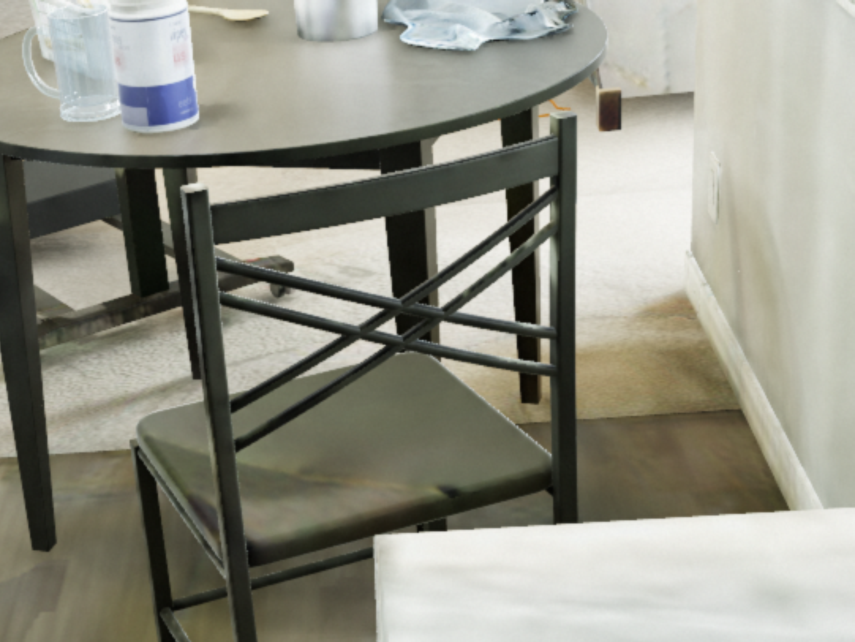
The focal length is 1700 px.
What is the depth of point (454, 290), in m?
3.73
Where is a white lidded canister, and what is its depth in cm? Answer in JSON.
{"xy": [149, 56], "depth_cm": 229.5}
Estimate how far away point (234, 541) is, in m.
1.87
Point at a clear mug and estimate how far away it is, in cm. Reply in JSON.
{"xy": [78, 90], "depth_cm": 241.3}
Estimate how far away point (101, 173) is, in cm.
414.4
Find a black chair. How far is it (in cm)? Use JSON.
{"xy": [389, 472], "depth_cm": 202.6}
